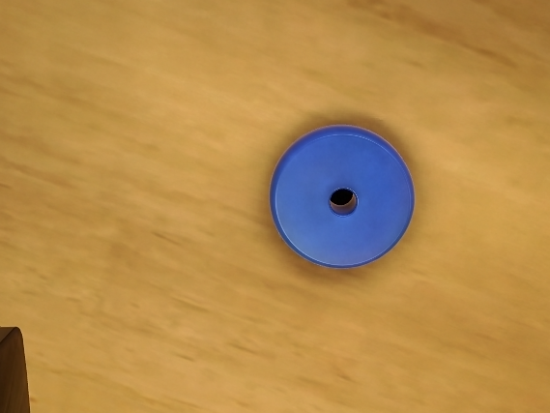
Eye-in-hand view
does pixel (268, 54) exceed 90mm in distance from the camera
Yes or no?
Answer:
yes
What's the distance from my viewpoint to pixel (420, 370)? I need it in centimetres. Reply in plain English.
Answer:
In camera coordinates, pixel (420, 370) has a depth of 23cm.
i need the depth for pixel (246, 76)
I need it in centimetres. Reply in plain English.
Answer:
Looking through the camera, pixel (246, 76) is about 21cm away.
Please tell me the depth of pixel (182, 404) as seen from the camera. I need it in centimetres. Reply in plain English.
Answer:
The depth of pixel (182, 404) is 24cm.
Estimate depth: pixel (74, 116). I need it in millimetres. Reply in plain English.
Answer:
The distance between the lens and pixel (74, 116) is 218mm.
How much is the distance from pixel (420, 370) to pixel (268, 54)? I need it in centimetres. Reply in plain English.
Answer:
The actual distance between pixel (420, 370) and pixel (268, 54) is close to 10cm.
